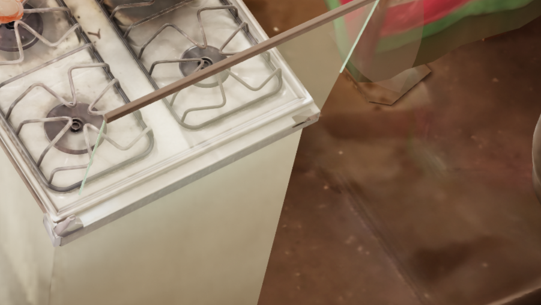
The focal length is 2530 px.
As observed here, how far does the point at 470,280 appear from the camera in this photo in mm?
5364

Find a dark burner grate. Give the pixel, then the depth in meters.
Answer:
(45, 181), 4.274 meters

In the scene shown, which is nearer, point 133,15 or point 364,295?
point 133,15

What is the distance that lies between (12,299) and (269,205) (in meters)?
0.506

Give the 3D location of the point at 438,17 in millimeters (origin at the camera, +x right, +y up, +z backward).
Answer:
(338, 270, -5077)

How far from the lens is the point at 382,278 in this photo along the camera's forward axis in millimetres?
5337

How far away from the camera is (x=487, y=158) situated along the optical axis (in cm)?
553.3

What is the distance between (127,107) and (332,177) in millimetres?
1668

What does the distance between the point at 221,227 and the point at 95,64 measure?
1.488 feet

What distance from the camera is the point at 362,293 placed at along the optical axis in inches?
209.16

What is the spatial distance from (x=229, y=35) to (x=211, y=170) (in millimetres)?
273

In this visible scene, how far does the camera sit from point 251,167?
4516 mm

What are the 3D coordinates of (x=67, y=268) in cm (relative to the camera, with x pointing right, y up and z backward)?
(-35.5, -20.2, -441.2)

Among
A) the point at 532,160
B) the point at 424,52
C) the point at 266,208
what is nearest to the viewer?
the point at 266,208

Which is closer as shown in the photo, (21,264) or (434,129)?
(21,264)

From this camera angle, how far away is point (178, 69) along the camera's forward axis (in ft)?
14.564

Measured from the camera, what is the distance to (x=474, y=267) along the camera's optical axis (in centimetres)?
538.1

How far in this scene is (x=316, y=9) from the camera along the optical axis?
5.686 m
